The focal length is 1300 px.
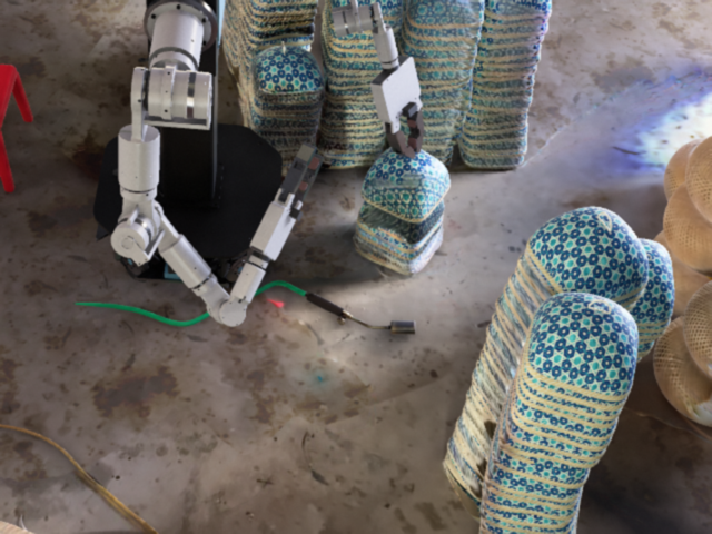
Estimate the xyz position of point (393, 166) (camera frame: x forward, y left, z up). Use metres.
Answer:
(3.686, -0.105, 0.284)

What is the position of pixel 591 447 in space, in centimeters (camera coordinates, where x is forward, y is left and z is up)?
(273.4, -49.3, -37.9)

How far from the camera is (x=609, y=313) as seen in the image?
102.67 inches

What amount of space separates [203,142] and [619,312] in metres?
1.364

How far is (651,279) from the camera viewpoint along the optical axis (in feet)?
9.868

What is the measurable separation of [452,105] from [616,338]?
1537 millimetres

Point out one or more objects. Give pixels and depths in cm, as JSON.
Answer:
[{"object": "basket", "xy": [421, 178], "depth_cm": 367.4}]

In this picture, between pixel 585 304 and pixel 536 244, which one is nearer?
pixel 585 304

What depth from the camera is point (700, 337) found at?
11.331ft

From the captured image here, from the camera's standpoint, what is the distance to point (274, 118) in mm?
3954

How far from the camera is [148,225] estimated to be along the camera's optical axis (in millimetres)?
3078

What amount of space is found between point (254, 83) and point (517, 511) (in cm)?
160.3

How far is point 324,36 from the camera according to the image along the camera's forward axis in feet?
12.788

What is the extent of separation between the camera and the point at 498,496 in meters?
2.906

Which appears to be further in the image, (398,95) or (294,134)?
(294,134)

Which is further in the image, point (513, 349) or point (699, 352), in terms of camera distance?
point (699, 352)

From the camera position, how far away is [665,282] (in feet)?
9.933

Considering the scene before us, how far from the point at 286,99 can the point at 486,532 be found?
1506mm
